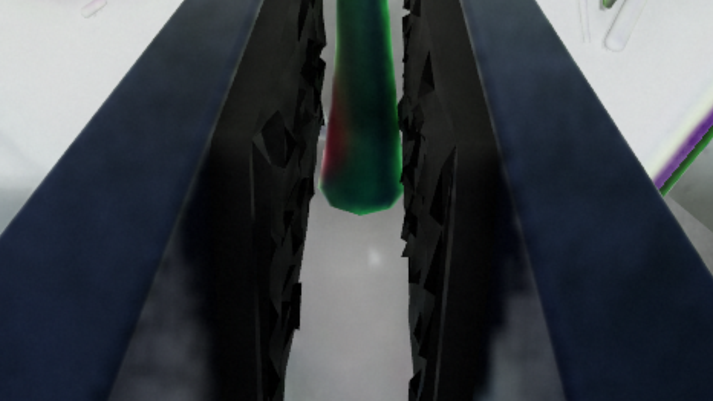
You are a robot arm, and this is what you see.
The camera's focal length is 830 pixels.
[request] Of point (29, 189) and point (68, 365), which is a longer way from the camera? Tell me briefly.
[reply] My answer is point (29, 189).
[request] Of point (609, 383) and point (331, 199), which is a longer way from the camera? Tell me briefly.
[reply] My answer is point (331, 199).
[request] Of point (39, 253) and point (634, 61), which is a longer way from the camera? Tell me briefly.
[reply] My answer is point (634, 61).
